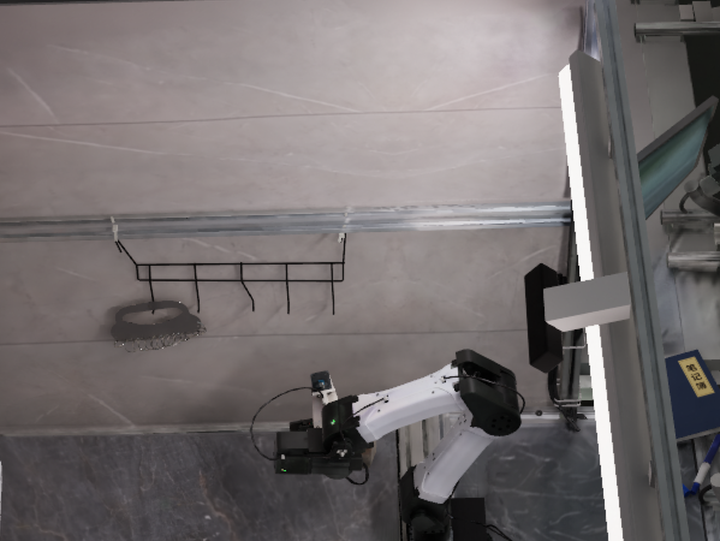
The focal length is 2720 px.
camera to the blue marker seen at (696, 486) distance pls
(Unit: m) 4.59 m.
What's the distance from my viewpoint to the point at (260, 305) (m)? 4.56 m.
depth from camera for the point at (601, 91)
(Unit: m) 3.96 m.
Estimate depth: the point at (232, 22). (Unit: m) 4.10 m.
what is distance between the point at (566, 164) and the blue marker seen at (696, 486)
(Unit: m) 0.63 m.
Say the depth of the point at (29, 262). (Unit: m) 4.46 m.
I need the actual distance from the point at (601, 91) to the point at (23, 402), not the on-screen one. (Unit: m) 1.30 m.
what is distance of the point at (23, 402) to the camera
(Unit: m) 4.72 m.
